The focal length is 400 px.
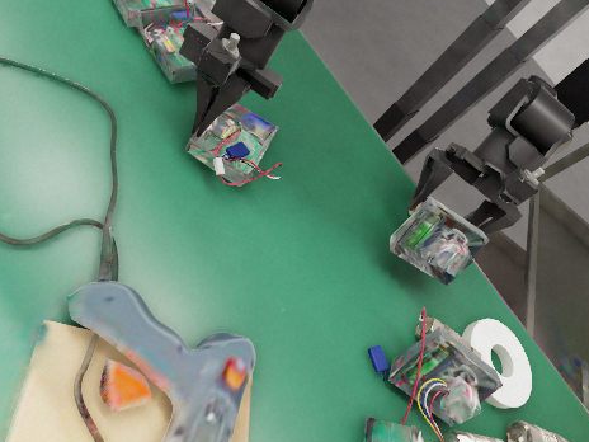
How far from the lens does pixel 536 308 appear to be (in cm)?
97.8

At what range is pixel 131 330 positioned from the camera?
0.320m

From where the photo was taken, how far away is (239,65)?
35.5 centimetres

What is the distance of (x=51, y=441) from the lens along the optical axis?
11.37 inches

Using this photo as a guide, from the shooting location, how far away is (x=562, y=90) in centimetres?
71.0

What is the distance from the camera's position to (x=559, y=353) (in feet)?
3.078

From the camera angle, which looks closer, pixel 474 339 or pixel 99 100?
pixel 99 100

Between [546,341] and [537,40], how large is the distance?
680 mm

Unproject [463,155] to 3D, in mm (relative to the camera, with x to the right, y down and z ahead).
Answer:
(204, -78, 473)

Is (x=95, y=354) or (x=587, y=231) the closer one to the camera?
(x=95, y=354)

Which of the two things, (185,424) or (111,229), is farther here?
(111,229)

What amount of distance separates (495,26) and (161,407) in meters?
0.950

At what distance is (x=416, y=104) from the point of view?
1049 millimetres

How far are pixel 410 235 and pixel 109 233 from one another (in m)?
0.330

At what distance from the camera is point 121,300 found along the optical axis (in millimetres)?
326

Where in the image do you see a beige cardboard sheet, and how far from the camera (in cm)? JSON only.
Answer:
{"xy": [50, 374], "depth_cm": 30.6}

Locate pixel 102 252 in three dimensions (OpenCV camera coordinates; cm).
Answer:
(-16.9, 2.7, 35.3)

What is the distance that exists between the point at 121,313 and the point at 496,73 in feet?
2.994
